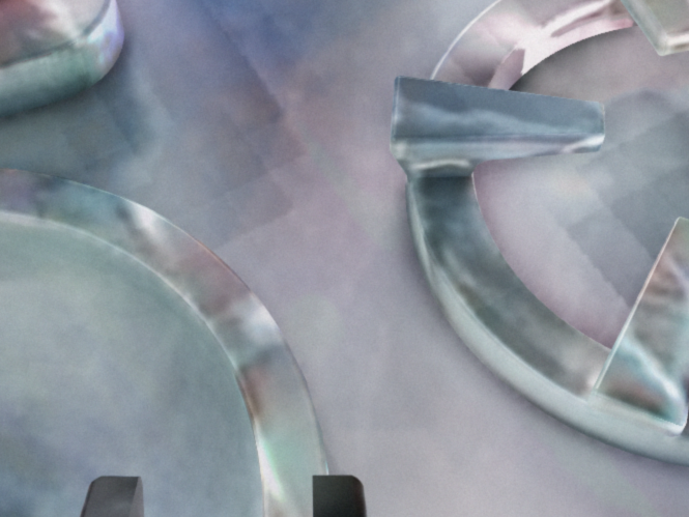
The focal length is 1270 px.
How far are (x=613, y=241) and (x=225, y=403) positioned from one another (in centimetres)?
9.3

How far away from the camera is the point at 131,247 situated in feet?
0.913

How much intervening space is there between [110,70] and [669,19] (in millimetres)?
131

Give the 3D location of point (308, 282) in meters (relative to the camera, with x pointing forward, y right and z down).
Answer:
(0.276, -0.008, 0.005)

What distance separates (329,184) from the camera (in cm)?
28.9

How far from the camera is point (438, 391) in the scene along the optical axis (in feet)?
0.860

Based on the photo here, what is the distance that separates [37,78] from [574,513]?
155mm

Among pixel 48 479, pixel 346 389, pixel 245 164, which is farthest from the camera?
pixel 48 479

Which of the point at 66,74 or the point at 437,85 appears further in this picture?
the point at 66,74

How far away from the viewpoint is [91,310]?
300 mm

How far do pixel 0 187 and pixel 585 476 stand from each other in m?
0.144

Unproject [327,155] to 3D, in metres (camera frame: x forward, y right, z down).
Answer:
(0.294, -0.004, -0.024)

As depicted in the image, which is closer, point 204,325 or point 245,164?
point 204,325

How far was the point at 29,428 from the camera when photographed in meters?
0.315

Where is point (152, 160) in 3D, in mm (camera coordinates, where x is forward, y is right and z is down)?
(293, -45, -23)

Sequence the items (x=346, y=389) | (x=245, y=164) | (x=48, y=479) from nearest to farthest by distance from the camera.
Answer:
1. (x=346, y=389)
2. (x=245, y=164)
3. (x=48, y=479)

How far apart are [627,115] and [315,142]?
0.074 metres

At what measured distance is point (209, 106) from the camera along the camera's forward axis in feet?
0.989

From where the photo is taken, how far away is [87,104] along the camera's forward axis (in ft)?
0.991

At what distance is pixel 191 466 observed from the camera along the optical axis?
29.4cm

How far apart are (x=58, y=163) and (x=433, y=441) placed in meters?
0.110

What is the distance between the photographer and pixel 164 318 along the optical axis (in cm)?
28.6
